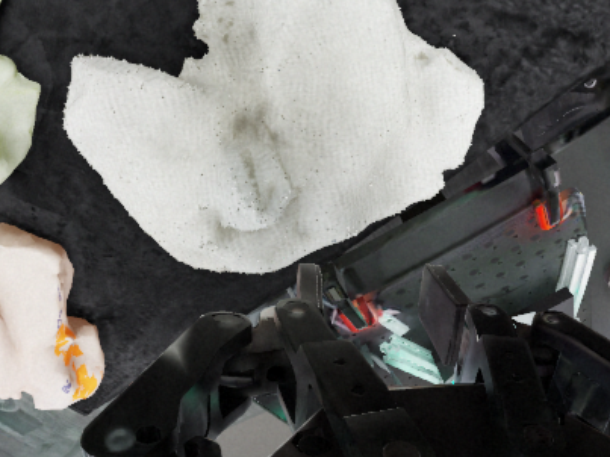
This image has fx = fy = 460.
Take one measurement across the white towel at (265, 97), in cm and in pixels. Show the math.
Actual span: about 17.7 cm
Edge pixels: (199, 11), (365, 226)
Span in pixels = sqrt((365 - 199)^2 + (226 - 11)^2) = 272 px
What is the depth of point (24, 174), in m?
0.31
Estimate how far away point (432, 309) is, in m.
0.15
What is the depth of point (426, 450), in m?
0.06
